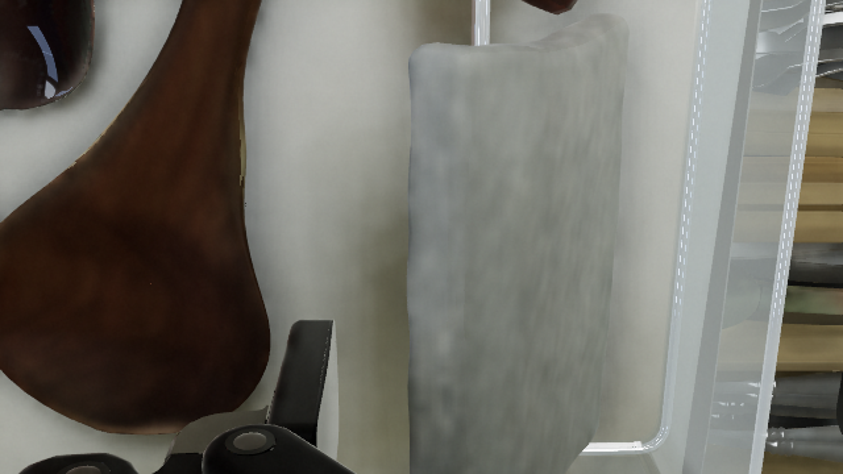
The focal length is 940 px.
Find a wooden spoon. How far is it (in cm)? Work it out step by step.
Position in the image: (109, 267)
Edge pixels: (5, 217), (244, 217)
Size in pixels = 244 - 5 = 239 px
Real size ~ 5.2 cm
Depth = focal length * real size / size in pixels = 940 * 5.2 / 239 = 20.5 cm
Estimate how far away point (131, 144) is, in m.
0.207
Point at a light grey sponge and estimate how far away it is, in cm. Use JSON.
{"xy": [495, 368], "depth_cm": 16.8}
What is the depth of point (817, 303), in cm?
41.2
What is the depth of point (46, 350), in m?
0.223
